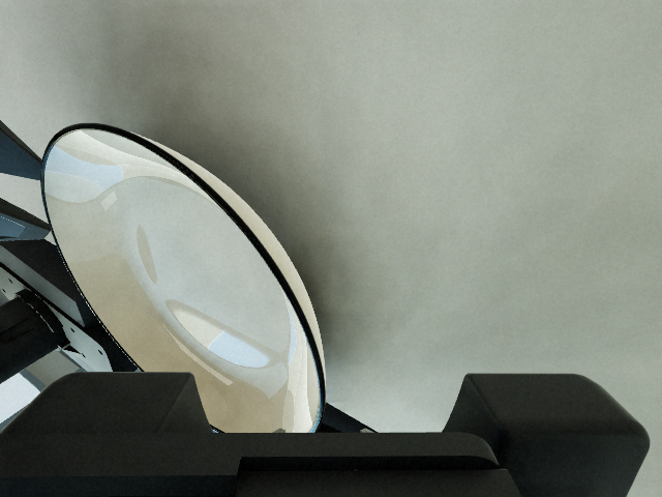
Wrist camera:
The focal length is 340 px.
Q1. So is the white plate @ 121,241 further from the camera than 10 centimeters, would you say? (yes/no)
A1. yes

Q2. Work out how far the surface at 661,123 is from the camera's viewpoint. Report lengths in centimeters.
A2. roughly 7.6 centimeters

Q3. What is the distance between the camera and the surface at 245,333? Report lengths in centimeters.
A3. roughly 18.9 centimeters

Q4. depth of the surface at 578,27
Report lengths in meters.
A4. roughly 0.075 meters

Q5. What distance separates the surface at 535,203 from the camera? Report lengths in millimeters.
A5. roughly 96 millimeters

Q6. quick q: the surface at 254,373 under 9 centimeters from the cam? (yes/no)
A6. no

